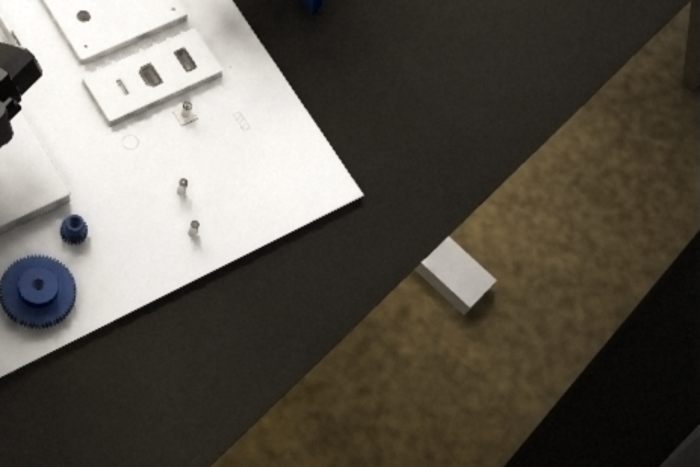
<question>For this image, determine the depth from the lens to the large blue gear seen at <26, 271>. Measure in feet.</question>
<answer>Its depth is about 3.9 ft.</answer>
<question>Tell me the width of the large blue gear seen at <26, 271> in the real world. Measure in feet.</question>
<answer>Roughly 0.2 ft.</answer>
